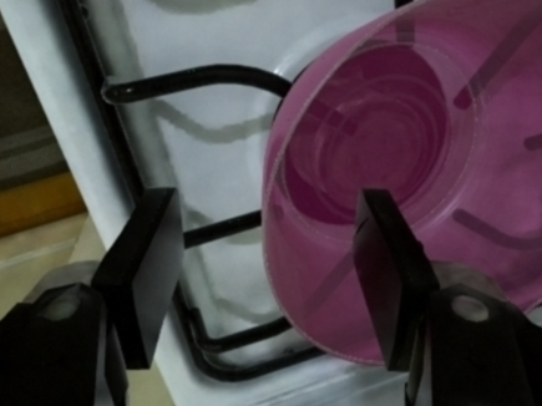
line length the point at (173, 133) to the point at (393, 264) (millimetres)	138
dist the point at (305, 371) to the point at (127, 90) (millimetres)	190
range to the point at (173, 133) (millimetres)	186
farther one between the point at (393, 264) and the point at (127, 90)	point at (127, 90)
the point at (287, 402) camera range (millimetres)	241
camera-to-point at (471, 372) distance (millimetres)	51
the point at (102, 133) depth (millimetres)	157
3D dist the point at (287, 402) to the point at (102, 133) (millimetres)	184
